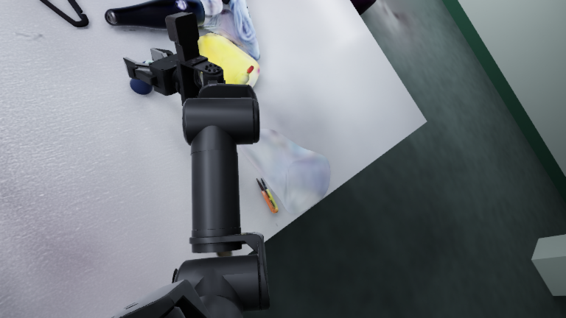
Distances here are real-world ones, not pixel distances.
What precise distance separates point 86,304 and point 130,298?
0.07 meters

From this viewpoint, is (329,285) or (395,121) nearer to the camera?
(395,121)

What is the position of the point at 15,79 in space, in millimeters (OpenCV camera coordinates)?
(-541, -160, 684)

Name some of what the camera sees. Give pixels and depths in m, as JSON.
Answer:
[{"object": "flat translucent bag", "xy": [295, 168], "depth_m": 1.015}, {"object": "black plastic clothes hanger", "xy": [57, 11], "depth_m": 0.773}]

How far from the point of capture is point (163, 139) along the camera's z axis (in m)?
0.82

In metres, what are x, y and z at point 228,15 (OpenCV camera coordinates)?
(-0.174, -0.455, 1.074)

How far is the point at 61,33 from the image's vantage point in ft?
2.52

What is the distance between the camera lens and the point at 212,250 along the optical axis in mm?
491

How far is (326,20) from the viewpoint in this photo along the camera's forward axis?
1398 millimetres

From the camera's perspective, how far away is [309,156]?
1.06 metres

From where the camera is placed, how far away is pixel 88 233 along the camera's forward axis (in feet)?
2.17

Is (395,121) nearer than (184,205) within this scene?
No

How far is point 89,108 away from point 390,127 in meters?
1.08

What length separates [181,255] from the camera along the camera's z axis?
2.440 ft

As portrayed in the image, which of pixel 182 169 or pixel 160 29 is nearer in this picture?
pixel 182 169

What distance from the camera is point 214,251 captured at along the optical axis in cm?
49.1

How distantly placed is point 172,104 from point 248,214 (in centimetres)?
34.2

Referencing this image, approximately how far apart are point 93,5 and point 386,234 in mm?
2027
